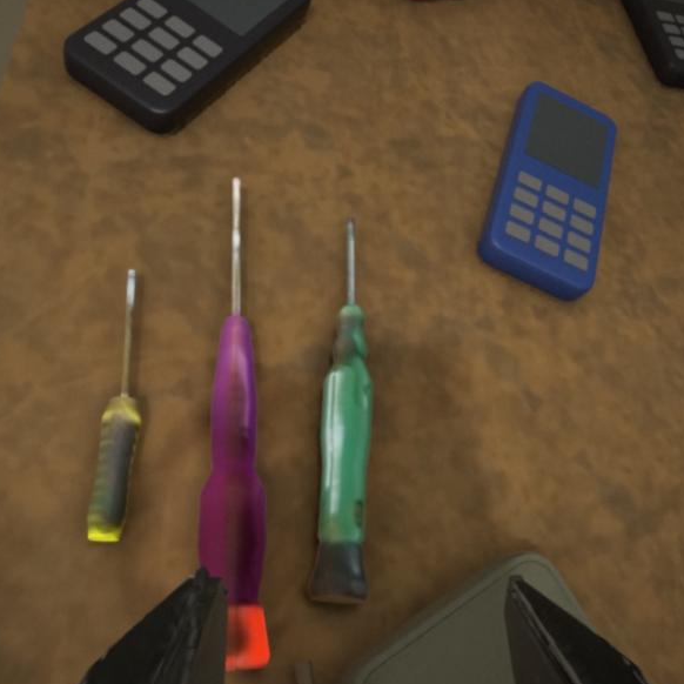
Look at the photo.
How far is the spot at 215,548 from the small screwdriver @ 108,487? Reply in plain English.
The distance of the spot at 215,548 from the small screwdriver @ 108,487 is about 35 millimeters.
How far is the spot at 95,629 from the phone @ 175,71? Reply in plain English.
The distance of the spot at 95,629 from the phone @ 175,71 is about 194 millimeters.
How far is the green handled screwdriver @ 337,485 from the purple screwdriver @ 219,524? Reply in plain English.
The distance of the green handled screwdriver @ 337,485 from the purple screwdriver @ 219,524 is about 38 millimeters.
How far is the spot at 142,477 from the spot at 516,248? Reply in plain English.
The distance of the spot at 142,477 from the spot at 516,248 is about 165 millimeters.
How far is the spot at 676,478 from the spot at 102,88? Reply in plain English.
The distance of the spot at 676,478 from the spot at 102,88 is about 263 millimeters.
